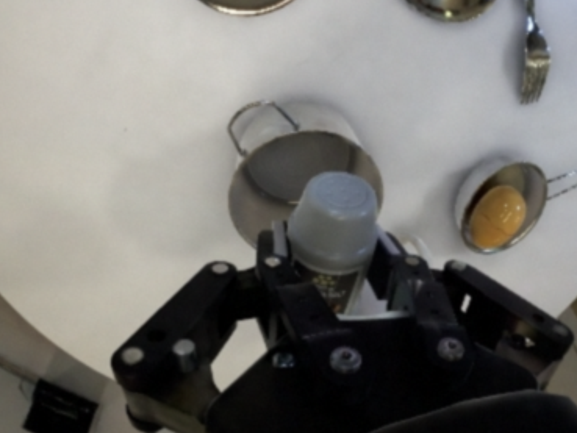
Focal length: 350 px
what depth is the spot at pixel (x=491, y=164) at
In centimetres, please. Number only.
26.7
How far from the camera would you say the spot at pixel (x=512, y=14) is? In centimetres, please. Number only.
20.6
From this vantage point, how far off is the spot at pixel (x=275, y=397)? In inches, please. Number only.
2.7
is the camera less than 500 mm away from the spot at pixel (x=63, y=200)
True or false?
true
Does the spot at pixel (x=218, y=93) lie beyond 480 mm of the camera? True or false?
false
